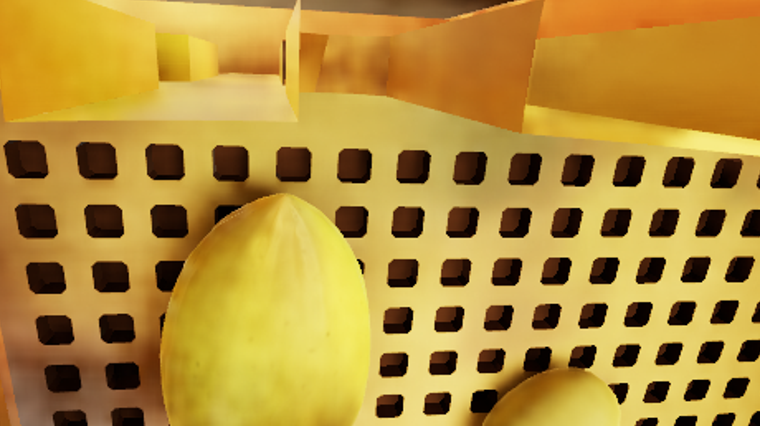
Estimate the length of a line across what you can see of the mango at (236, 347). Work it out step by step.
Physical size ≈ 5.5 cm
Endpoints: (160, 347), (370, 347)
Size in pixels = 370 - 160 = 210 px
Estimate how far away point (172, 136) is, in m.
0.143
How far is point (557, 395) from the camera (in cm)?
16.9
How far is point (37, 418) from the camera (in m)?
0.169
